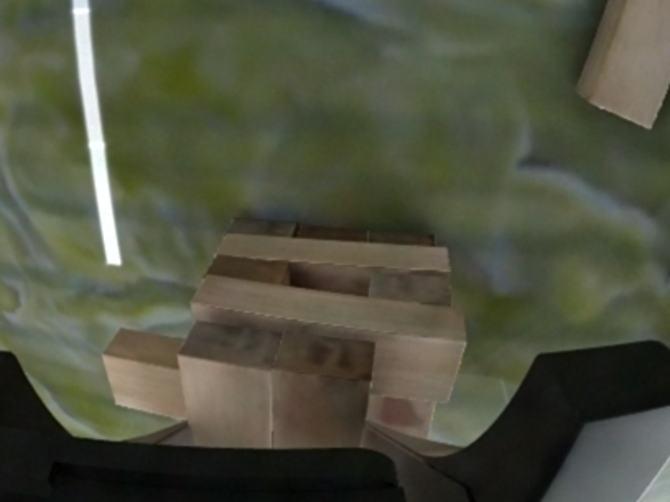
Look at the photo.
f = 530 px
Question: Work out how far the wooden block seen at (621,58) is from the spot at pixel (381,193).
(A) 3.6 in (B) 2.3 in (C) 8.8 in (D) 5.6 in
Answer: (A) 3.6 in

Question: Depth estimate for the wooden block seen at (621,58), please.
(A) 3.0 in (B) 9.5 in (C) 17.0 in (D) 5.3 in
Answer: (D) 5.3 in

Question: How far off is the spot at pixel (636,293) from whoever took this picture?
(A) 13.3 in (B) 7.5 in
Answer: (B) 7.5 in

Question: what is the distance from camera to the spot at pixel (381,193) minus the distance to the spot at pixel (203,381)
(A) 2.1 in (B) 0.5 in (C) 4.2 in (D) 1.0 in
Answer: (A) 2.1 in

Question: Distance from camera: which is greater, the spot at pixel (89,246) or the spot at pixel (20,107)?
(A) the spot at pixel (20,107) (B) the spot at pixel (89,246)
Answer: (B) the spot at pixel (89,246)

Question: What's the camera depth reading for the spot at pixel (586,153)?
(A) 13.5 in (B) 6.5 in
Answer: (B) 6.5 in

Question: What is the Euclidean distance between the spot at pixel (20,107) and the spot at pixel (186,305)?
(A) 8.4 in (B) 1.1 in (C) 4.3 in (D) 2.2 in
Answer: (C) 4.3 in

